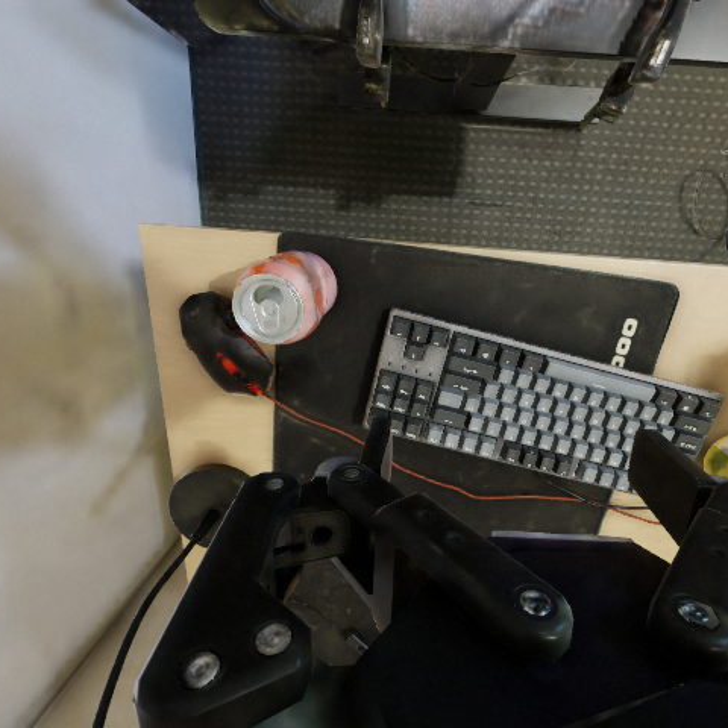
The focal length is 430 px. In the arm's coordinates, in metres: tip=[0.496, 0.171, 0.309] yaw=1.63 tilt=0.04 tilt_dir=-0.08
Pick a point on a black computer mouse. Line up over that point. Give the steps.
Black computer mouse: pixel (219, 335)
Spot straight below the gripper: (462, 298)
Offset right in the picture ≈ -0.241 m
Offset up in the picture ≈ -0.043 m
Picture right, in the arm's axes = (cos(yaw), sin(yaw)) = (cos(1.63), sin(1.63)) = (-0.059, 0.998)
Picture up, in the arm's axes = (-sin(yaw), cos(yaw)) = (-0.998, -0.059)
Move = offset right × picture right + offset up × picture up = -0.241 × (-0.059, 0.998) + (-0.043) × (-0.998, -0.059) = (0.057, -0.238) m
New position = tip + move = (0.496, 0.171) + (0.057, -0.238) = (0.553, -0.067) m
Length of the move = √(0.057² + (-0.238)²) = 0.245 m
Lined up before the move (within 0.02 m)? 0.245 ≥ 0.02, so no
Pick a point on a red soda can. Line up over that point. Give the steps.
Red soda can: pixel (291, 285)
Spot straight below the gripper: (462, 298)
Offset right in the picture ≈ -0.136 m
Offset up in the picture ≈ 0.025 m
Picture right, in the arm's axes = (cos(yaw), sin(yaw)) = (cos(1.63), sin(1.63)) = (-0.059, 0.998)
Picture up, in the arm's axes = (-sin(yaw), cos(yaw)) = (-0.998, -0.059)
Move = offset right × picture right + offset up × picture up = -0.136 × (-0.059, 0.998) + 0.025 × (-0.998, -0.059) = (-0.017, -0.137) m
New position = tip + move = (0.496, 0.171) + (-0.017, -0.137) = (0.479, 0.034) m
Length of the move = √((-0.017)² + (-0.137)²) = 0.138 m
Lined up before the move (within 0.02 m)? 0.138 ≥ 0.02, so no
